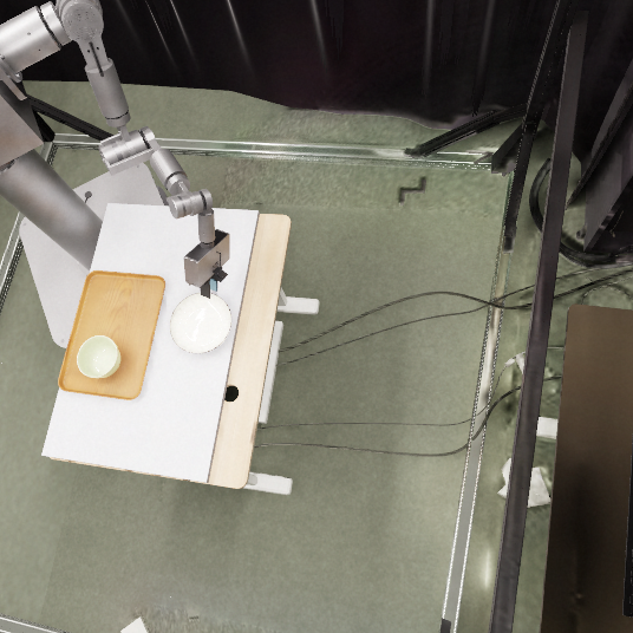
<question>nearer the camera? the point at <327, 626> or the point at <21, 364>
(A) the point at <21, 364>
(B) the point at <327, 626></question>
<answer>B</answer>
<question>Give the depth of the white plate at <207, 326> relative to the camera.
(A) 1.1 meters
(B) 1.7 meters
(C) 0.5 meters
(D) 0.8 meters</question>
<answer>B</answer>
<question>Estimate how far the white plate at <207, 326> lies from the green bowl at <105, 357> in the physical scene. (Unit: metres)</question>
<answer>0.3 meters</answer>
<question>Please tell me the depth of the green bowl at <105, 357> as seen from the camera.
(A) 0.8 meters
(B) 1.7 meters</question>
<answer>B</answer>
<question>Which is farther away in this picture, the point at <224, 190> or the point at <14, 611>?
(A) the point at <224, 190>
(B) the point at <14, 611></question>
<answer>A</answer>
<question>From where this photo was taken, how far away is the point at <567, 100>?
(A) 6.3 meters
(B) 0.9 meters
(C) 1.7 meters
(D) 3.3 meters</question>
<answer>C</answer>
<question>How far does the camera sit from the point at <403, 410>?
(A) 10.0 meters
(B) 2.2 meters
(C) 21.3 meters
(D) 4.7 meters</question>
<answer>B</answer>
